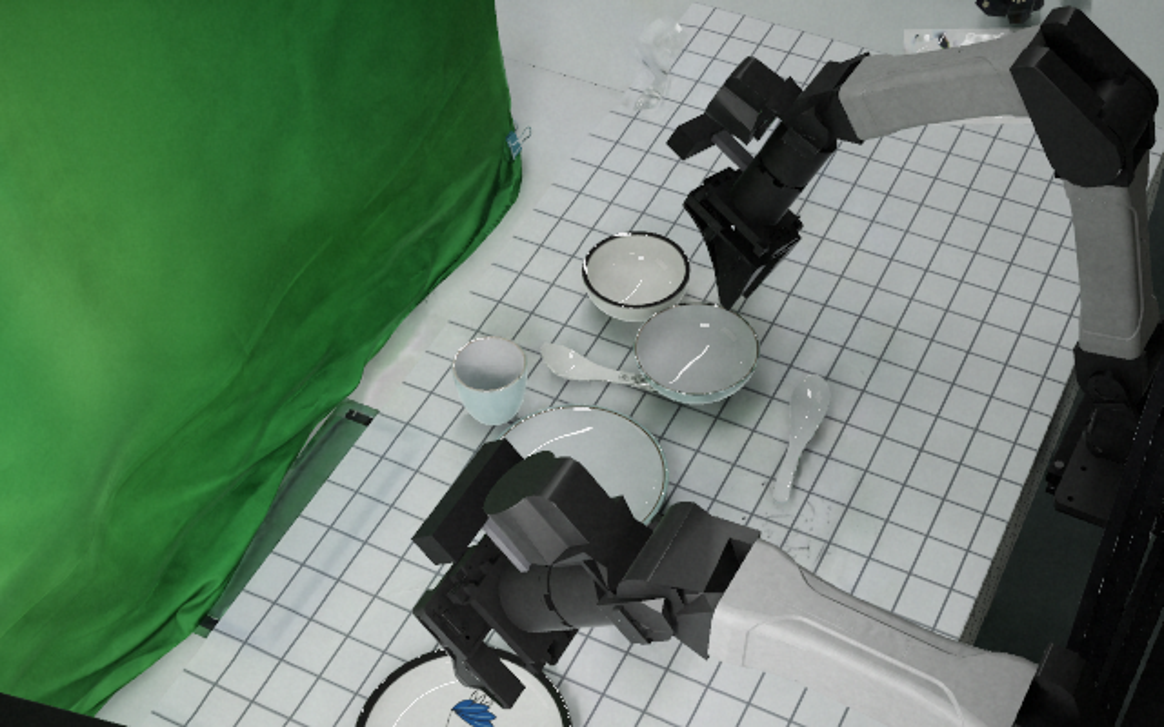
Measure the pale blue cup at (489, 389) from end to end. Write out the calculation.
True size ≈ 8.7 cm
Opposite edges: (489, 336), (489, 424)
Size in the image = 424 − 336 = 88 px
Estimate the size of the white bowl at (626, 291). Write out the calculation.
True size ≈ 11.1 cm
Opposite edges: (582, 276), (689, 276)
Size in the image = 689 − 582 = 107 px
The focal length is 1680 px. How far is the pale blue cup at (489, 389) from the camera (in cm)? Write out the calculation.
Depth = focal length × true size / size in the image = 1680 × 8.7 / 88 = 166.1 cm
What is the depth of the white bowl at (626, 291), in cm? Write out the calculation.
Depth = focal length × true size / size in the image = 1680 × 11.1 / 107 = 174.3 cm
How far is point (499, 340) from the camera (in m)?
1.66
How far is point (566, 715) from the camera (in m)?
1.44
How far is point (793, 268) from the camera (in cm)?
181.3
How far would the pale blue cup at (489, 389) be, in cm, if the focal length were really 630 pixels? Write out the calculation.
Depth = focal length × true size / size in the image = 630 × 8.7 / 88 = 62.3 cm
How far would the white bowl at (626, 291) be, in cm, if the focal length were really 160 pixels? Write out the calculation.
Depth = focal length × true size / size in the image = 160 × 11.1 / 107 = 16.6 cm
